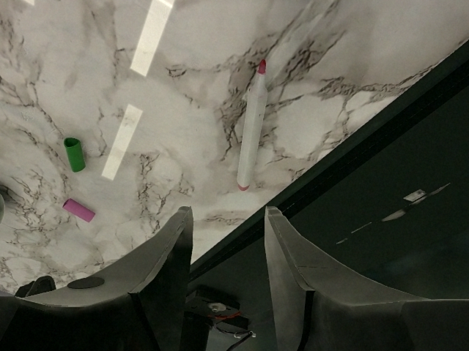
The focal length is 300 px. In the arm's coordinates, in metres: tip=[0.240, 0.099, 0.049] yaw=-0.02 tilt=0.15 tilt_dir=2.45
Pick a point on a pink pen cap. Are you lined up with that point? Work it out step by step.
Pink pen cap: pixel (88, 216)
Spot straight below the gripper: (248, 94)
Gap right in the image ≈ -0.167 m
Gap up in the image ≈ -0.153 m
Image right, in the arm's axes = (cos(yaw), sin(yaw)) = (cos(-0.02), sin(-0.02)) = (1.000, -0.020)
Image up, in the arm's axes = (-sin(yaw), cos(yaw)) = (0.020, 1.000)
Move = gap right × image right + gap up × image up = -0.167 × (1.000, -0.020) + (-0.153) × (0.020, 1.000) = (-0.170, -0.150) m
New position = tip + move = (0.240, 0.099) + (-0.170, -0.150) = (0.070, -0.051) m
Length of the move = √((-0.170)² + (-0.150)²) = 0.227 m
Lined up (within 0.02 m)? 0.227 ≥ 0.02, so no
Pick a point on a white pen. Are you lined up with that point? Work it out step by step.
White pen: pixel (248, 159)
Spot straight below the gripper: (248, 94)
Gap right in the image ≈ 0.003 m
Gap up in the image ≈ -0.047 m
Image right, in the arm's axes = (cos(yaw), sin(yaw)) = (cos(-0.02), sin(-0.02)) = (1.000, -0.020)
Image up, in the arm's axes = (-sin(yaw), cos(yaw)) = (0.020, 1.000)
Move = gap right × image right + gap up × image up = 0.003 × (1.000, -0.020) + (-0.047) × (0.020, 1.000) = (0.002, -0.047) m
New position = tip + move = (0.240, 0.099) + (0.002, -0.047) = (0.242, 0.052) m
Length of the move = √(0.002² + (-0.047)²) = 0.047 m
Lined up (within 0.02 m)? 0.047 ≥ 0.02, so no
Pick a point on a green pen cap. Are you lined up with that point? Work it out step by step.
Green pen cap: pixel (75, 153)
Spot straight below the gripper: (248, 94)
Gap right in the image ≈ -0.142 m
Gap up in the image ≈ -0.060 m
Image right, in the arm's axes = (cos(yaw), sin(yaw)) = (cos(-0.02), sin(-0.02)) = (1.000, -0.020)
Image up, in the arm's axes = (-sin(yaw), cos(yaw)) = (0.020, 1.000)
Move = gap right × image right + gap up × image up = -0.142 × (1.000, -0.020) + (-0.060) × (0.020, 1.000) = (-0.143, -0.057) m
New position = tip + move = (0.240, 0.099) + (-0.143, -0.057) = (0.097, 0.042) m
Length of the move = √((-0.143)² + (-0.057)²) = 0.154 m
Lined up (within 0.02 m)? 0.154 ≥ 0.02, so no
